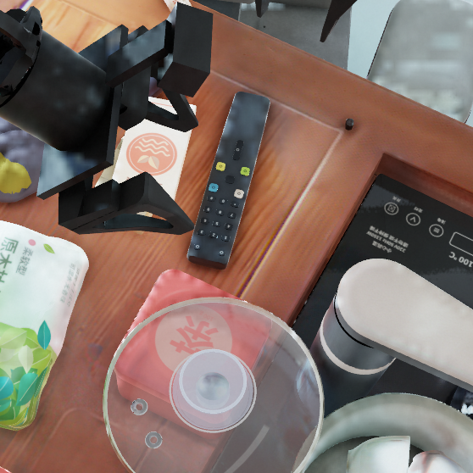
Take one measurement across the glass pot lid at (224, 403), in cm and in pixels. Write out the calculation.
Physical size ≈ 15.6 cm
Edges: (102, 403), (324, 403)
Size in pixels = 324 − 102 = 222 px
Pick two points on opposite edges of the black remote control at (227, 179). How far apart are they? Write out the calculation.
Physical size ≈ 3.7 cm
Edges: (210, 174), (249, 186)
Size in pixels = √((249 − 210)² + (186 − 174)²) = 41 px
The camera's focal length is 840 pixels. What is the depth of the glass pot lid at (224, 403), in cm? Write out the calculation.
Distance from the camera = focal length × physical size ÷ size in pixels = 840 × 15.6 ÷ 222 = 59.0 cm
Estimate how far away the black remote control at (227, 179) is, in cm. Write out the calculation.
Distance from the camera = focal length × physical size ÷ size in pixels = 840 × 3.7 ÷ 41 = 75.8 cm
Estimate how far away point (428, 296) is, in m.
0.536
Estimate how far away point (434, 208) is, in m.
0.783
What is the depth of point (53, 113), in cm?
49.1
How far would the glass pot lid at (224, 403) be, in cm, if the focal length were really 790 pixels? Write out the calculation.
Distance from the camera = focal length × physical size ÷ size in pixels = 790 × 15.6 ÷ 222 = 55.5 cm
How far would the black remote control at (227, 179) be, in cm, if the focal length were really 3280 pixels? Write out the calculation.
Distance from the camera = focal length × physical size ÷ size in pixels = 3280 × 3.7 ÷ 41 = 296.0 cm
